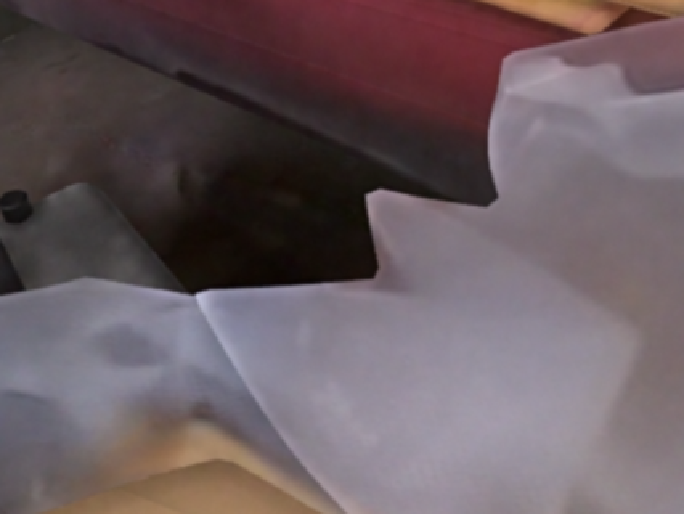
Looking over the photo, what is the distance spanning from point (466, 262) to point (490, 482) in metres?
0.07

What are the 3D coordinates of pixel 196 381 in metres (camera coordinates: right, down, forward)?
(-0.058, 0.049, 0.313)

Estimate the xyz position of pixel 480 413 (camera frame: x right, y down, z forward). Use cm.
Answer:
(4.3, 4.9, 26.3)

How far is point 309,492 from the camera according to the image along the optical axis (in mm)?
289

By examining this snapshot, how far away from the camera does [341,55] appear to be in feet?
1.62

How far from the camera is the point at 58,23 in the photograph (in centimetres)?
73.9

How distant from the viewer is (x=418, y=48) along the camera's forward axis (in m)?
0.45

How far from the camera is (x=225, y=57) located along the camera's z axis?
23.02 inches

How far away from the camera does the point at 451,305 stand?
0.27m

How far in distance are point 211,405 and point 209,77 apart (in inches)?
14.48

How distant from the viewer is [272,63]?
1.810 ft

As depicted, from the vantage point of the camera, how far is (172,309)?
0.31m

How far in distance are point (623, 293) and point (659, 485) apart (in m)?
0.06

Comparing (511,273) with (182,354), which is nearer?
(511,273)

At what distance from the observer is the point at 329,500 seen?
284mm

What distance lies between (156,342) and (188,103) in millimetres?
1271

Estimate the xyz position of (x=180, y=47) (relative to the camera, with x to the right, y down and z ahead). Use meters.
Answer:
(-0.130, -0.169, 0.618)

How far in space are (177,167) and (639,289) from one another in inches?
46.67

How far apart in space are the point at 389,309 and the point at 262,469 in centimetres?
8.1
